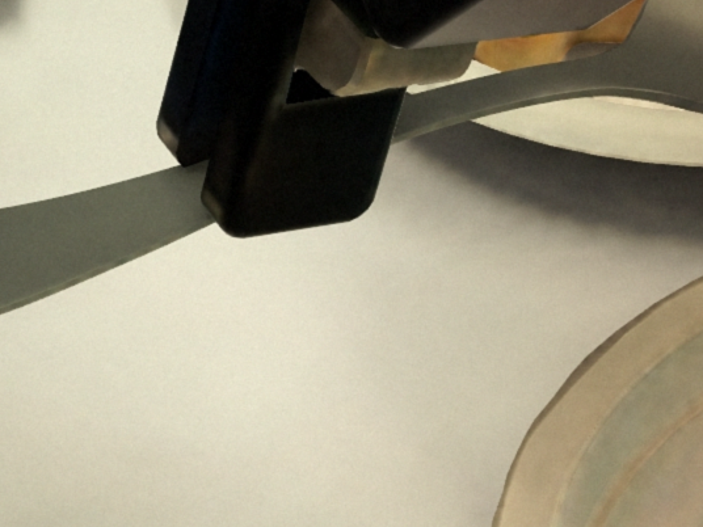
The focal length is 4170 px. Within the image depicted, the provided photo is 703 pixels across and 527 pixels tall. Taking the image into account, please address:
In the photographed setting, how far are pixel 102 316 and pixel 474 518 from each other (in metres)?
0.07

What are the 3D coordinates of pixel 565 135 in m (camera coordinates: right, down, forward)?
(0.033, -0.020, 0.648)

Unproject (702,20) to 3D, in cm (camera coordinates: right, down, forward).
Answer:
(4.5, -3.1, 54.0)

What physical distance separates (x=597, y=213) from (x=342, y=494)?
0.08m

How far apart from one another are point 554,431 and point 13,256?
8.6cm

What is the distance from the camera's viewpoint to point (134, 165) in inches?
26.20

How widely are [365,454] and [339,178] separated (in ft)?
0.42

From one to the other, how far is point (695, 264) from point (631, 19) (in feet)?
0.17

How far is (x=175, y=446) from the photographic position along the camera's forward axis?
2.030 ft

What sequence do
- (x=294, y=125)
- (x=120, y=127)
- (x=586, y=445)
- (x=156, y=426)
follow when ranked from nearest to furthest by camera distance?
1. (x=294, y=125)
2. (x=586, y=445)
3. (x=156, y=426)
4. (x=120, y=127)

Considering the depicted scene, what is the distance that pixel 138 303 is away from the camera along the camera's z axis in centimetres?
64.2

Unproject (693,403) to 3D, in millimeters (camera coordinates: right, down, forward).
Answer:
(46, 19, 556)

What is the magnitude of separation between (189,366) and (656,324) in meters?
0.10

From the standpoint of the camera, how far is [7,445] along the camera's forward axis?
0.62 m

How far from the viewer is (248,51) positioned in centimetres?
48.1

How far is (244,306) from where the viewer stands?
25.28 inches

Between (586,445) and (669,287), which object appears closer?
(586,445)

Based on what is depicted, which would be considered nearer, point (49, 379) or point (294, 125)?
point (294, 125)

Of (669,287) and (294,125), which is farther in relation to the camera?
(669,287)

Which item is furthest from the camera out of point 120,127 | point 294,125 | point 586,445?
point 120,127

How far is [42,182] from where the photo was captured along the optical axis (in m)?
0.66

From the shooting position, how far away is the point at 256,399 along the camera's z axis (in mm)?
627

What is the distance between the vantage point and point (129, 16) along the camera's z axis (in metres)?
0.69
